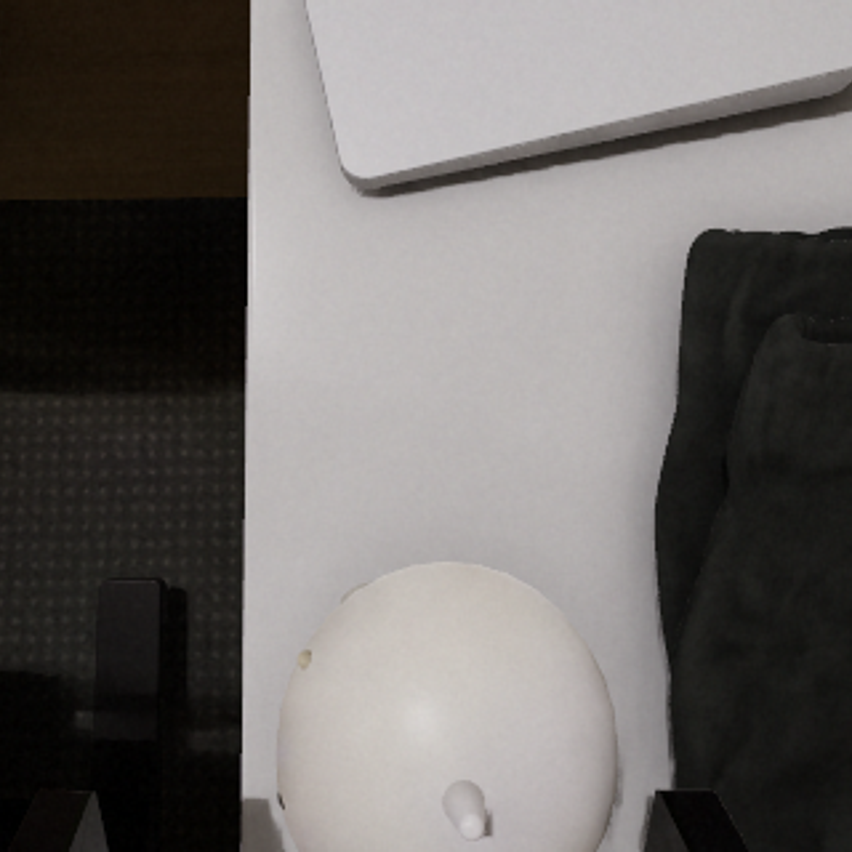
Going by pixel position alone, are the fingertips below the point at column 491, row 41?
Yes.
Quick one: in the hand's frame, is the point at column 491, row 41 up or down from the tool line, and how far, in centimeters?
Shift 11.2 cm up.
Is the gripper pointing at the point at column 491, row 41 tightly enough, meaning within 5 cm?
no
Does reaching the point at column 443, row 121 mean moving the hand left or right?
From what I can see, right.
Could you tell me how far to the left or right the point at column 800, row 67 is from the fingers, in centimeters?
8.8 cm right, more or less.
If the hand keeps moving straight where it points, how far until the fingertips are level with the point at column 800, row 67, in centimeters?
The point at column 800, row 67: 8.2 cm.
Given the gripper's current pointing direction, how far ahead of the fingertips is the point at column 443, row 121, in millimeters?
About 82 mm along the axis.
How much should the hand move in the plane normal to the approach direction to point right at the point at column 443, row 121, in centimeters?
Move 1.5 cm right and 9.6 cm up.
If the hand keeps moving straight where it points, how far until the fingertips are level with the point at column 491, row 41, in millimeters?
That'd be 90 mm.
